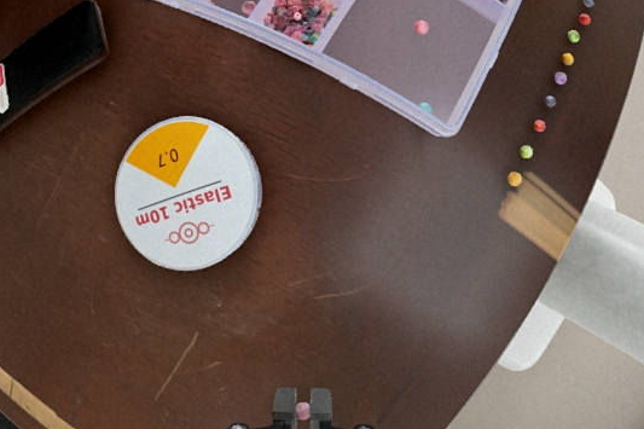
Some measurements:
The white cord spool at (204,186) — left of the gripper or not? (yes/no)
yes
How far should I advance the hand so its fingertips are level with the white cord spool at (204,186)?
22 millimetres in the pointing direction.
